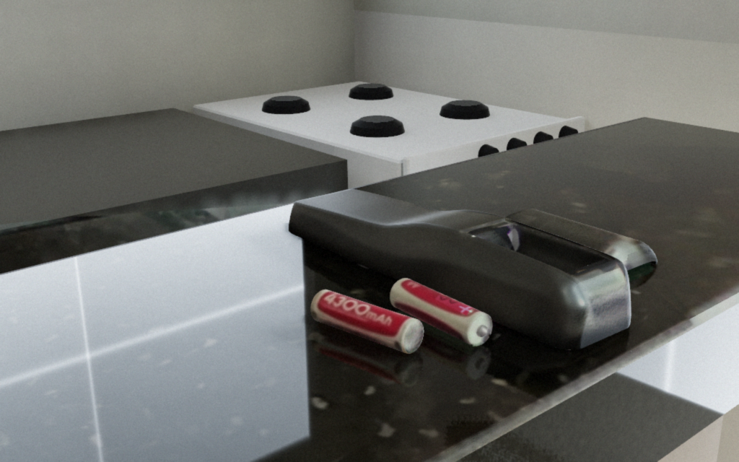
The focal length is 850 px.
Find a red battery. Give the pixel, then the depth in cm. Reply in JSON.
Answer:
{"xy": [418, 304], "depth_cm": 36.3}

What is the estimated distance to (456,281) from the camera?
0.383 m

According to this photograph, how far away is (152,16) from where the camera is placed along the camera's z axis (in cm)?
164.5

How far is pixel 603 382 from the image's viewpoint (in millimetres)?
330

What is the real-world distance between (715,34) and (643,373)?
3.701 ft

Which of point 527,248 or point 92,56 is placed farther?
point 92,56

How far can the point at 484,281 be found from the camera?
37.1 cm

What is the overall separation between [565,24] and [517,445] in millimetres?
1346

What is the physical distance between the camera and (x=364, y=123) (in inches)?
56.95

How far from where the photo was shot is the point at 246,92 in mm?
1825

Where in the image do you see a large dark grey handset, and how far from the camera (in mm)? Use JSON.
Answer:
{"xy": [568, 274], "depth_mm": 342}

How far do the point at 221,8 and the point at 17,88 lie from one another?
442 millimetres

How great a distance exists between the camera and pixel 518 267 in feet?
1.173

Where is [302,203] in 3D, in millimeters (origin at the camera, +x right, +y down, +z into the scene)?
(-38, -15, 475)

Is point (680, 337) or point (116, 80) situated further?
point (116, 80)

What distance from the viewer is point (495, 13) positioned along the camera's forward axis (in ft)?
5.412

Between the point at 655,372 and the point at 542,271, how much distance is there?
65 millimetres

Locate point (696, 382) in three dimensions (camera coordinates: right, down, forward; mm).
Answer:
(148, 69, 386)
